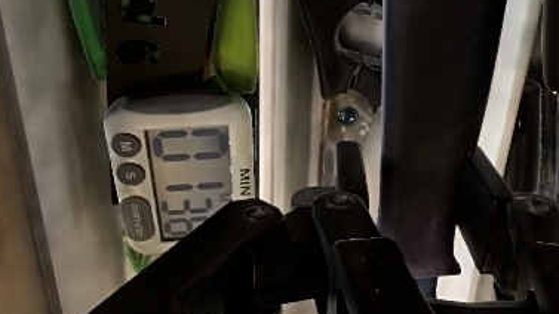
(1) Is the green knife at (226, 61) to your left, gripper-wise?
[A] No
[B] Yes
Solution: B
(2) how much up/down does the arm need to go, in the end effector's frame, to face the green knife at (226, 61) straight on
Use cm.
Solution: 1.6 cm up
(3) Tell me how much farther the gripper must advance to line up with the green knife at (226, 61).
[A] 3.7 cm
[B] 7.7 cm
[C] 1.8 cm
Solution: B
